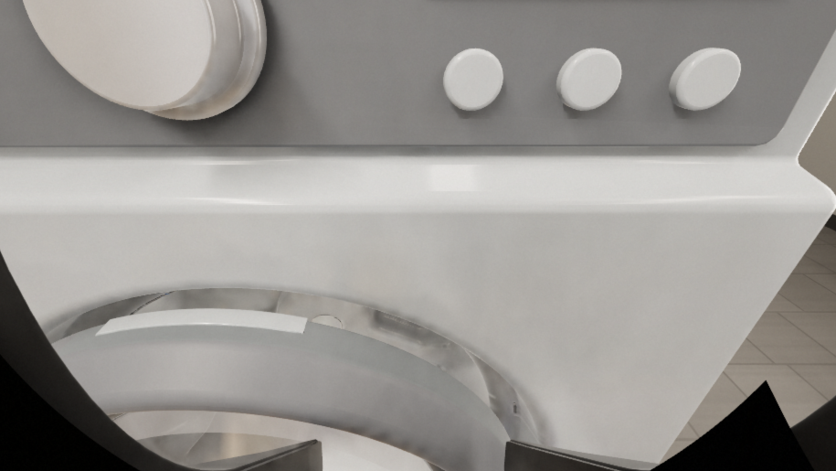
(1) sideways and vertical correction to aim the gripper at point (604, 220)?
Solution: Right by 5.5 centimeters, then up by 7.5 centimeters
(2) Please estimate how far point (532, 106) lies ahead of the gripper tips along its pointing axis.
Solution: Approx. 1.2 centimeters
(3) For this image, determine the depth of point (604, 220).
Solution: Approx. 9.8 centimeters
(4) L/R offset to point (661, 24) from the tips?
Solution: Right by 6.3 centimeters
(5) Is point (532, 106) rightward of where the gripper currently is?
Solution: Yes
